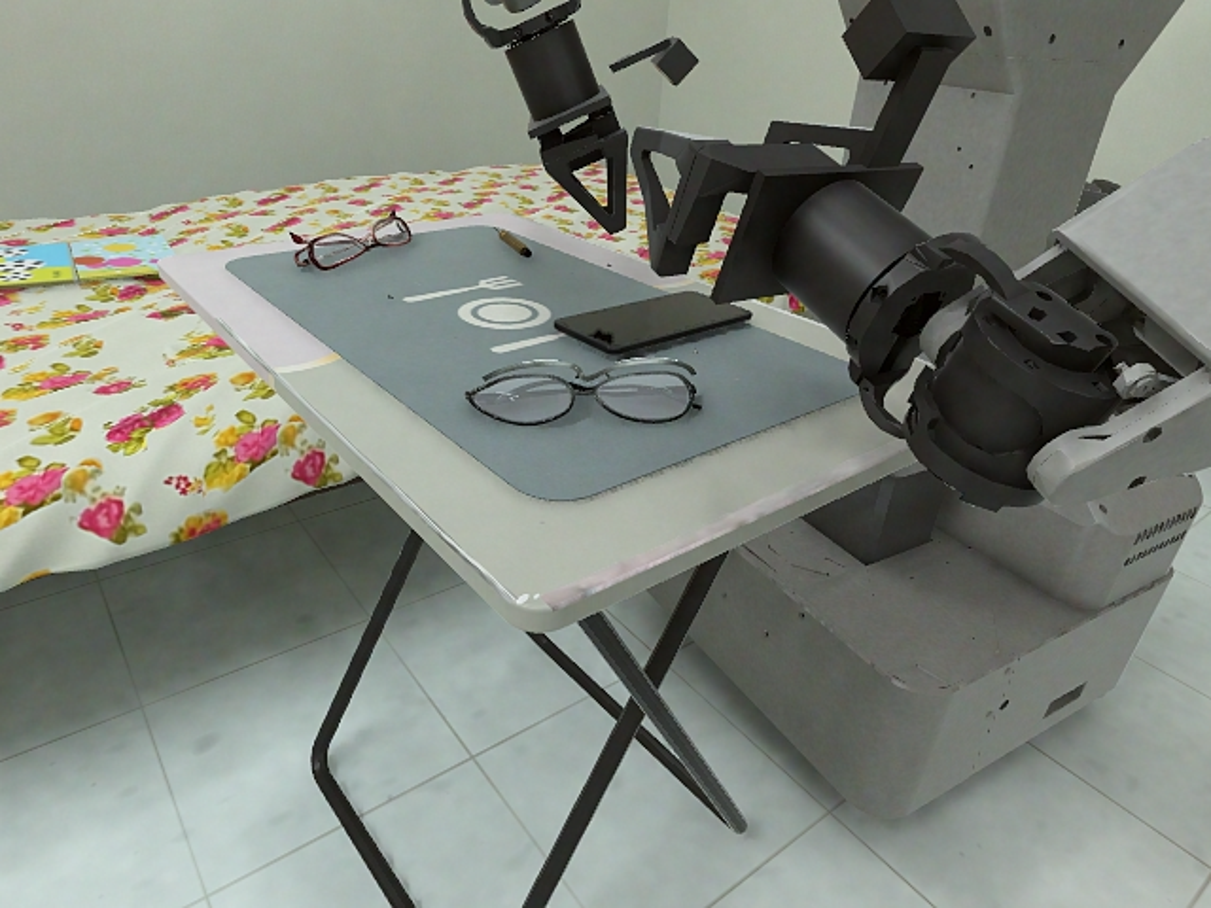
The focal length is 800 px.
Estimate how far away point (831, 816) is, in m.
0.94
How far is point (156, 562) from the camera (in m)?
1.27
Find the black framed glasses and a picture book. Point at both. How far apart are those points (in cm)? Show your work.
Black framed glasses: at (534, 392), depth: about 47.8 cm
Picture book: at (53, 263), depth: about 130.3 cm
Difference in the image plane: about 89.7 cm
Depth difference = 130.3 - 47.8 = 82.5 cm
Straight-line distance = sqrt(difference in the image plane^2 + depth difference^2) = sqrt(89.7^2 + 82.5^2) = 121.9 cm
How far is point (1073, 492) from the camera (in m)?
0.29
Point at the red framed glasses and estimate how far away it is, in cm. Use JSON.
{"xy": [390, 233], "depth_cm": 77.0}
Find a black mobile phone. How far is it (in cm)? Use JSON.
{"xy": [648, 316], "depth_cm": 62.6}
